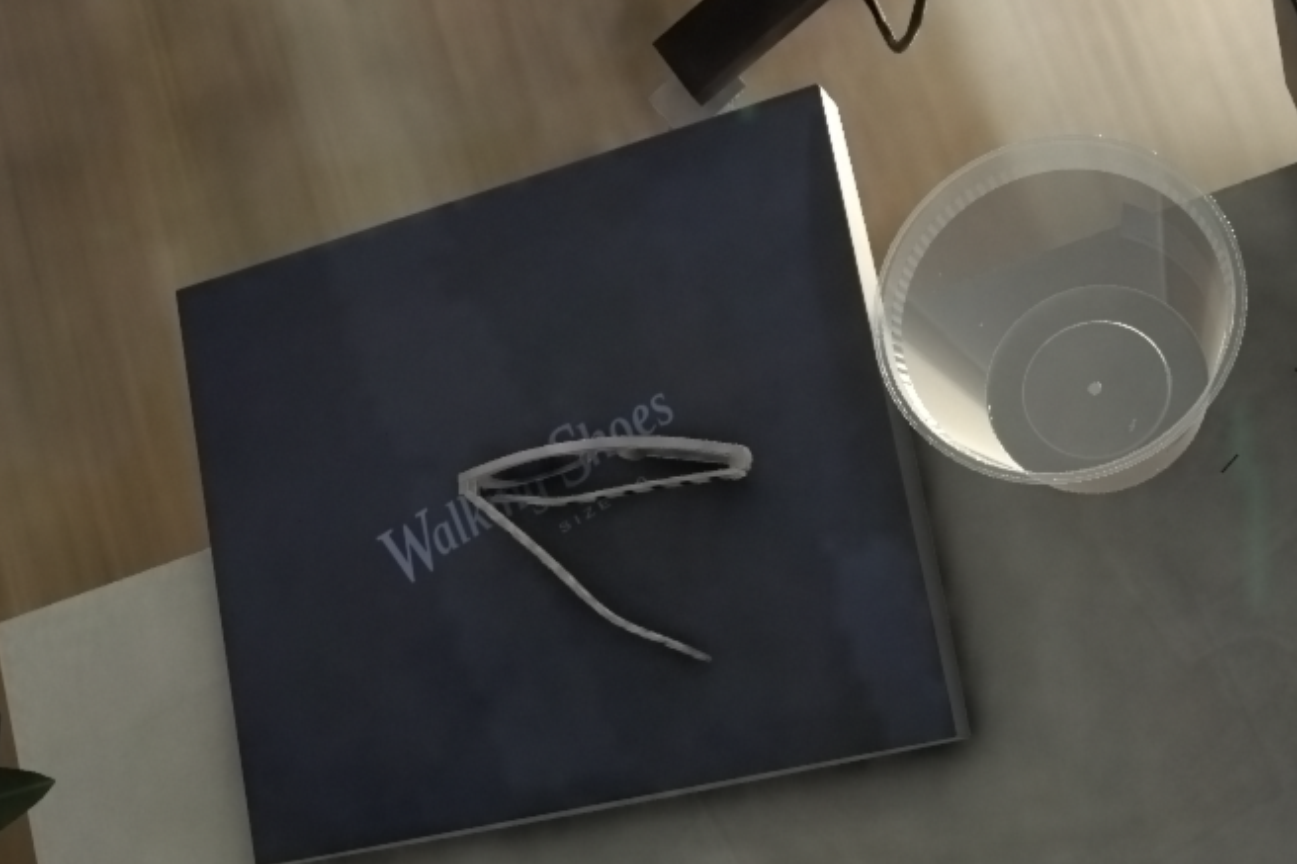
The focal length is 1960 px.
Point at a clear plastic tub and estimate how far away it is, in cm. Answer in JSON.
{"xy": [997, 398], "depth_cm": 78.9}
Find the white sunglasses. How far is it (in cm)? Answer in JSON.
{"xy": [564, 455], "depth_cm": 80.5}
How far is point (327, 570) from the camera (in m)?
0.872
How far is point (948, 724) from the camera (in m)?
0.753
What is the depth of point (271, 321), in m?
0.899
